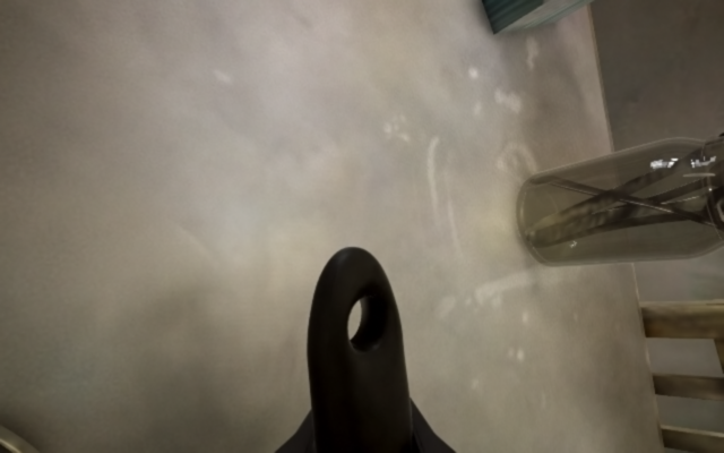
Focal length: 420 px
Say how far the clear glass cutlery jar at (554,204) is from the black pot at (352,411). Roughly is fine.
0.24 metres
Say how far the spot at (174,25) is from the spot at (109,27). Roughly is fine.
0.03 metres
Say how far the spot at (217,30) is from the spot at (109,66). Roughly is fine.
0.06 metres
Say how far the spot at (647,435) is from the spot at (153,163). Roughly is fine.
0.48 metres
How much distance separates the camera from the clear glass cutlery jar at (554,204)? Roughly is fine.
0.30 metres
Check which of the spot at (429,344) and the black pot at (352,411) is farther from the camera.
The spot at (429,344)
